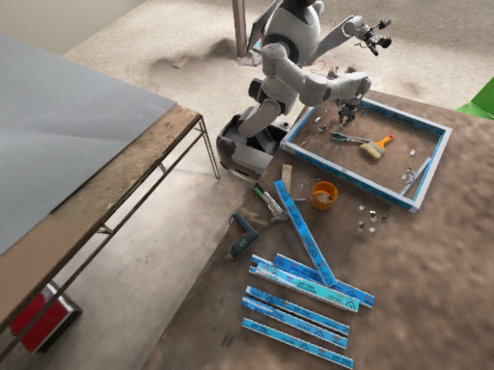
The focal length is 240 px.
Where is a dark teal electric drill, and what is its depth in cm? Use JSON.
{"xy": [234, 251], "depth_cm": 109.0}
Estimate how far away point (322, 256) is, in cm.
105.2
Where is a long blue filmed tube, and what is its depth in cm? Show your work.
Location: (302, 228)
Endpoints: (277, 181), (331, 285)
Apparent size = √((331 − 277)² + (285 − 181)²) = 117 px
Physical size ≈ 53.6 cm
Depth = focal length × physical size ÷ apparent size = 240 × 53.6 ÷ 117 = 109.9 cm
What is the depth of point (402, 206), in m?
1.191
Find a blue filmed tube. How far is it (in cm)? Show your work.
Location: (311, 314)
Endpoints: (246, 289), (349, 331)
Apparent size = √((349 − 246)² + (331 − 289)²) = 111 px
Physical size ≈ 42.3 cm
Depth = focal length × physical size ÷ apparent size = 240 × 42.3 ÷ 111 = 91.5 cm
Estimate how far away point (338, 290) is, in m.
1.002
